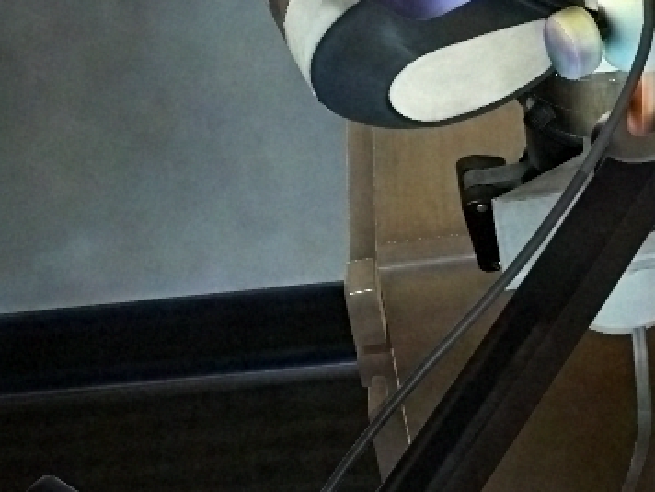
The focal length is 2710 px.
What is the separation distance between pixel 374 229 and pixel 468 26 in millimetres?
412

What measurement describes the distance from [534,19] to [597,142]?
308 mm

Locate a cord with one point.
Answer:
(643,445)

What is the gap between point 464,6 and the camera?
1035mm

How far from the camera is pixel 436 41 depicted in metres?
1.035

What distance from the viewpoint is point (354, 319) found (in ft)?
4.590

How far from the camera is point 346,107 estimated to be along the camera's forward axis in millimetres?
1067

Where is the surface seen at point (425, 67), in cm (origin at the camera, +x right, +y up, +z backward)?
(3.8, 6.9, -104.5)

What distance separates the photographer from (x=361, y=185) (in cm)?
146.9

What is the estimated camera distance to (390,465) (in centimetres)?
147.1

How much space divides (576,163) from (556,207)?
407 millimetres

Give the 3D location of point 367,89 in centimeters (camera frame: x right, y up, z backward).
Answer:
(1.5, 6.1, -105.2)

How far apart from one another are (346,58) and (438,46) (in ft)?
0.119

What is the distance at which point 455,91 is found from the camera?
3.485ft

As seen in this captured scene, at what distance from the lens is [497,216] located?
1.134 metres
